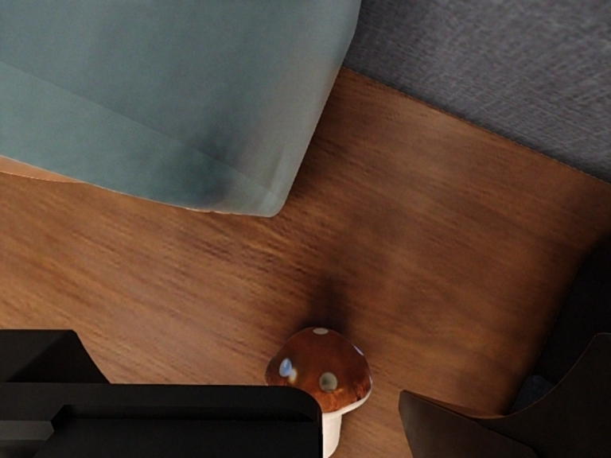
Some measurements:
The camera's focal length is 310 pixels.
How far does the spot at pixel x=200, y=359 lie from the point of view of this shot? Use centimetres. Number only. 18.9
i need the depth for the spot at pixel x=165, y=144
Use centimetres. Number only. 4.6
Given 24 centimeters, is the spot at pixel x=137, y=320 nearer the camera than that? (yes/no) Yes.
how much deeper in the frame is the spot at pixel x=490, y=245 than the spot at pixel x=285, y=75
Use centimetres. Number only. 11.3
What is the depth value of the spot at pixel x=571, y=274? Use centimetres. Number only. 17.9
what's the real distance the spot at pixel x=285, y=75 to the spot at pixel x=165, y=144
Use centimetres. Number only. 3.4
